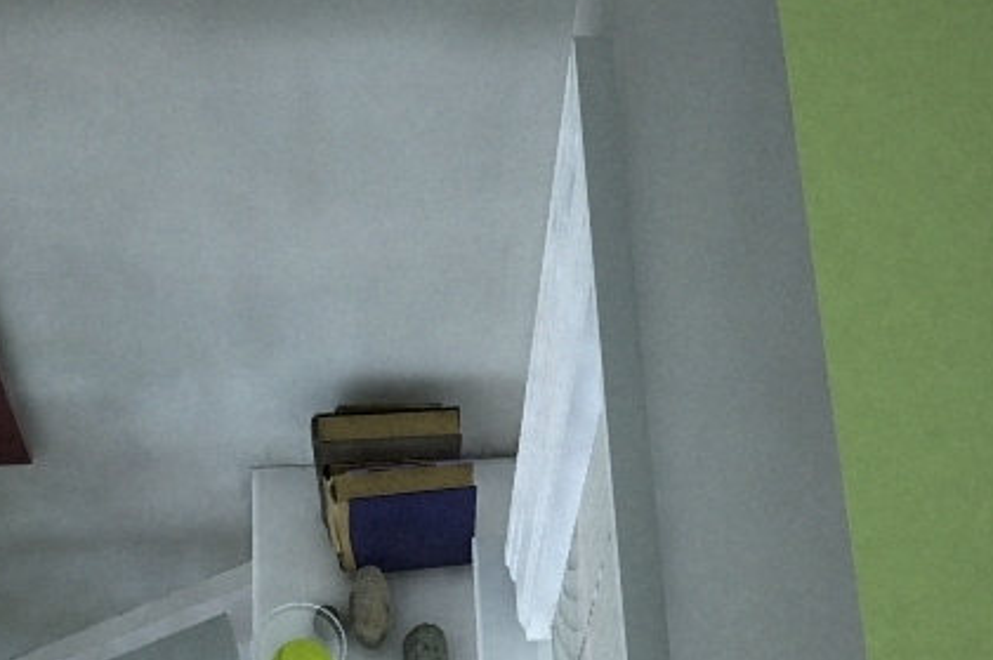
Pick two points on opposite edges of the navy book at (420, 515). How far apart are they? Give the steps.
Physical span ≈ 14.9 cm
Endpoints: (330, 525), (476, 510)
Span in the image = √((476 − 330)² + (525 − 510)²) = 147 px
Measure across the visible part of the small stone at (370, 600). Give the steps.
Physical span ≈ 8.9 cm
Endpoints: (370, 565), (370, 649)
Span in the image = 649 − 565 = 84 px
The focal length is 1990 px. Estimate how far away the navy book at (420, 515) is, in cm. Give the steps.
Distance = focal length × physical span ÷ span in the image = 1990 × 14.9 ÷ 147 = 201.7 cm
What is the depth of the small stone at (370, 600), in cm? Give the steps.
Distance = focal length × physical span ÷ span in the image = 1990 × 8.9 ÷ 84 = 210.8 cm
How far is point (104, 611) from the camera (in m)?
2.594
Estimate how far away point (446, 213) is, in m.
1.745
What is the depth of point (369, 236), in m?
1.776
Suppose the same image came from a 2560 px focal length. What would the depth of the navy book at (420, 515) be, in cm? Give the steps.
Distance = focal length × physical span ÷ span in the image = 2560 × 14.9 ÷ 147 = 259.5 cm
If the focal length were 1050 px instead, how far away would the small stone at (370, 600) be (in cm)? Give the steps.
Distance = focal length × physical span ÷ span in the image = 1050 × 8.9 ÷ 84 = 111.2 cm
